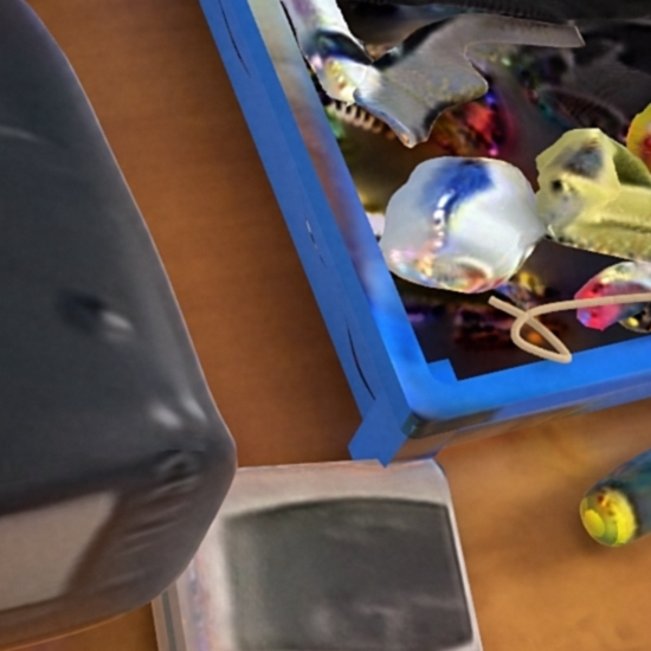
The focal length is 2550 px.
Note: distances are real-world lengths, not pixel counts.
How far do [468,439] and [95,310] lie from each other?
24.4cm

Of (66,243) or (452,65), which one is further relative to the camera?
(452,65)

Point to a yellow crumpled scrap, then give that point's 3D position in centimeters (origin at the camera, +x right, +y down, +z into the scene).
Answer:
[627,221], at (10.0, -3.4, 84.3)

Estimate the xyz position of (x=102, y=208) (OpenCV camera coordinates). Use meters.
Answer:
(-0.060, -0.032, 0.692)

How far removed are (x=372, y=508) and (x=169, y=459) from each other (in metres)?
0.175

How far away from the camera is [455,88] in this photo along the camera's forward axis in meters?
0.873

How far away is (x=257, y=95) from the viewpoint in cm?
90.3

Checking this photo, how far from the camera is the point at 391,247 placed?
0.824 m

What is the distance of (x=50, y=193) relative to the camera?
0.685 m

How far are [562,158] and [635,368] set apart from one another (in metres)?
0.075

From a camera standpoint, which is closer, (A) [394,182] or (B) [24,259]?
(B) [24,259]

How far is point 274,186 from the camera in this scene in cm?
91.6

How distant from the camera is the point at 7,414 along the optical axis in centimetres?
65.1

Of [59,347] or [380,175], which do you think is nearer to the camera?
[59,347]

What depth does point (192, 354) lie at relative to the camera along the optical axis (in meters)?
0.692

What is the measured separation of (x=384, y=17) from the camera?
0.906 metres

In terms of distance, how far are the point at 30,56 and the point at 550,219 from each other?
19.9 centimetres

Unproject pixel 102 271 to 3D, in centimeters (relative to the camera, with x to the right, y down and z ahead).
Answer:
(-5.9, -1.4, 68.0)
